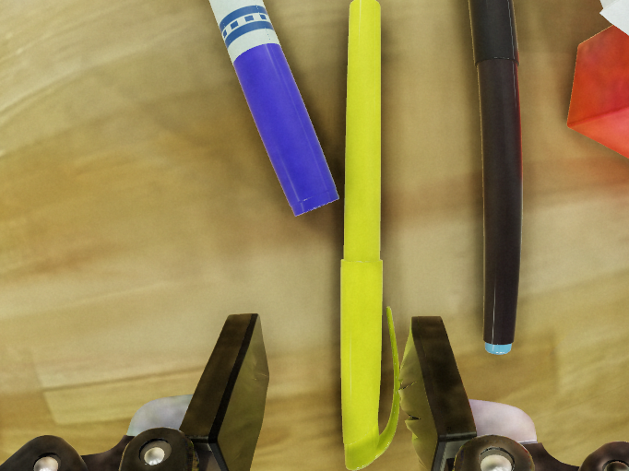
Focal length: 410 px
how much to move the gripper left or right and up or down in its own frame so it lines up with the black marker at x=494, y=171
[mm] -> To center the black marker at x=494, y=171 on the tool axis, the gripper moves 44mm right and 35mm up.
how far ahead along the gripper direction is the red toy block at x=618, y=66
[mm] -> 30mm from the fingertips.
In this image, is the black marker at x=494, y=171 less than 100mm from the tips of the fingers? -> yes
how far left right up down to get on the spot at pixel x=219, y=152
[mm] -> Approximately 32mm left and 40mm up.
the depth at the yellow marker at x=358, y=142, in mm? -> About 103mm from the camera.
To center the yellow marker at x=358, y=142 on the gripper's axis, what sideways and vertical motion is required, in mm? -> 7mm right and 42mm up to line up with the yellow marker at x=358, y=142.
